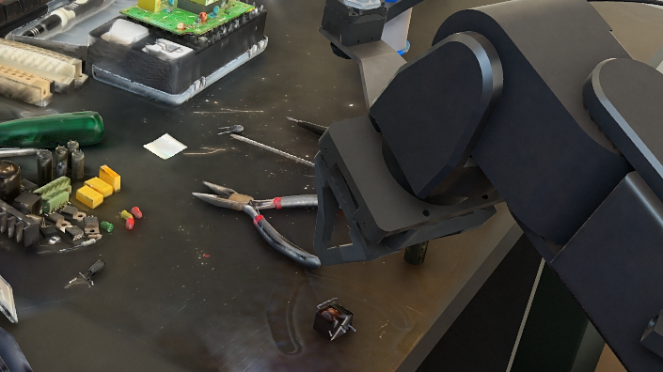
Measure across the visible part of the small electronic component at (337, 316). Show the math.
True span ≈ 2.6 cm
Edges: (313, 326), (351, 311)
Span in pixels = √((351 − 313)² + (326 − 311)²) = 41 px
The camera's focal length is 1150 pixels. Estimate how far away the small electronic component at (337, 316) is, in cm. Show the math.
Depth = focal length × true span ÷ span in pixels = 1150 × 2.6 ÷ 41 = 72.9 cm
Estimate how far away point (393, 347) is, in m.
0.720
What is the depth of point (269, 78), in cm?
100.5
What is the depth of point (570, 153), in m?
0.480
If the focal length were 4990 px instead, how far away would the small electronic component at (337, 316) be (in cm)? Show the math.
Depth = focal length × true span ÷ span in pixels = 4990 × 2.6 ÷ 41 = 316.4 cm
